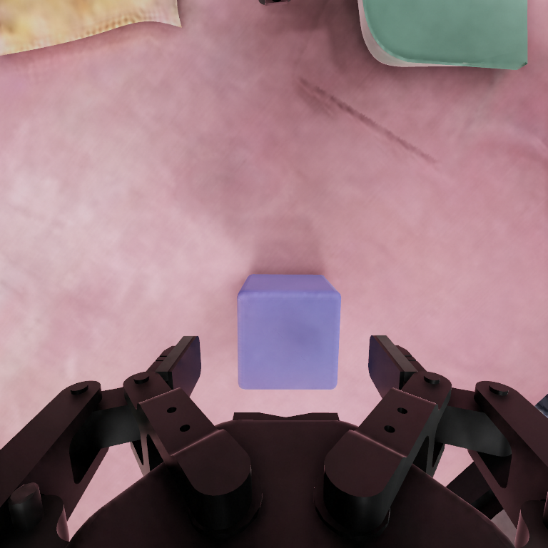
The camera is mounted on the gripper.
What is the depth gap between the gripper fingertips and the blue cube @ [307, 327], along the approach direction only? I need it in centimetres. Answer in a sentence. The along-axis distance from the fingertips to the blue cube @ [307, 327] works out to 4.0 cm.
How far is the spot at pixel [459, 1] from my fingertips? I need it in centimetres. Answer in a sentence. From the end effector fingertips to the spot at pixel [459, 1] it is 28.0 cm.
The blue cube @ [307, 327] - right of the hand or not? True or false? true
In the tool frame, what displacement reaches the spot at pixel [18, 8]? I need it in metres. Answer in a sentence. Using the gripper's own axes, the move from the fingertips to the spot at pixel [18, 8] is 0.191 m left, 0.215 m up and 0.096 m forward.
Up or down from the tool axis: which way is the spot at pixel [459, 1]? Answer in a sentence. In the gripper's own frame, the vertical direction toward the spot at pixel [459, 1] is up.
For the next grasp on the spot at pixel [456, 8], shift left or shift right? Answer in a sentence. To reach the spot at pixel [456, 8], the hand has to go right.
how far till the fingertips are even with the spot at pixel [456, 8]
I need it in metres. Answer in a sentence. The approach depth from the fingertips to the spot at pixel [456, 8] is about 0.109 m.
